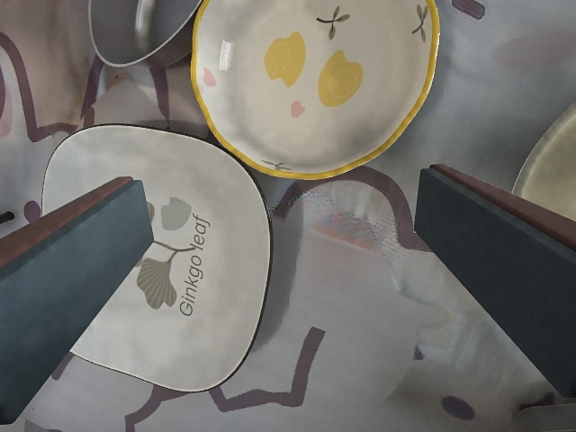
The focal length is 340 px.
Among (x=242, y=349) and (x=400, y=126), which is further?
(x=242, y=349)

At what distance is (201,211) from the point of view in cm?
25.9

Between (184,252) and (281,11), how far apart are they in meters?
0.192

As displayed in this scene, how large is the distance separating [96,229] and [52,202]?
241 mm

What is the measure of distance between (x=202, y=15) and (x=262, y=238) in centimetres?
14.7

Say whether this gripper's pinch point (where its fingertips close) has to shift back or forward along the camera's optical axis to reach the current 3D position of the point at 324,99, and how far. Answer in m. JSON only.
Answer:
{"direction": "forward", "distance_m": 0.122}

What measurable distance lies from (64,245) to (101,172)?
233 millimetres

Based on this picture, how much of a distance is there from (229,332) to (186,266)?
6.3 centimetres

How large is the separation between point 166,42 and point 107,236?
188 mm

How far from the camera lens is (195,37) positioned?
0.701ft

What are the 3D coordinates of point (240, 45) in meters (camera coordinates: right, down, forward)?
(-0.034, -0.122, 0.241)

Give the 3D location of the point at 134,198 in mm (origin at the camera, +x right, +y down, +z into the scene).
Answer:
(-41, -5, 89)

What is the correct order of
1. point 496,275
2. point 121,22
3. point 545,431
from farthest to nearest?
point 121,22, point 545,431, point 496,275

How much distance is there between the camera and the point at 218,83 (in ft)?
0.777

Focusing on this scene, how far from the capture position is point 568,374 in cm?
4.7

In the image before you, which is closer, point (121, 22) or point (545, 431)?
point (545, 431)

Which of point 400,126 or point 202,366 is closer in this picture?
point 400,126

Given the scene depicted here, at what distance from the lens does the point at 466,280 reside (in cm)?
7.3

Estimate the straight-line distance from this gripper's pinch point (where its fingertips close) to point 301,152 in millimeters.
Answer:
133

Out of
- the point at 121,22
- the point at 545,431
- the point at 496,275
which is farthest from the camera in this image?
the point at 121,22

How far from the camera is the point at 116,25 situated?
0.245 meters

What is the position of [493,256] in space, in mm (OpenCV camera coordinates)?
(39, 8, 64)

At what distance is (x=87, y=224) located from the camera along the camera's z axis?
6.8cm

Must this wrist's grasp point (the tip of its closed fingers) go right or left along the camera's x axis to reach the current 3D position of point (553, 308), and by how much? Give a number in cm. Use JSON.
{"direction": "right", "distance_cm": 4.1}

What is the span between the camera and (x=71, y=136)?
0.797 ft

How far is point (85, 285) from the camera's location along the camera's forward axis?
66 millimetres

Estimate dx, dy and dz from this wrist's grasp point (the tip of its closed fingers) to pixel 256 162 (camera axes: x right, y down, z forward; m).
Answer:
(-0.019, -0.026, 0.103)
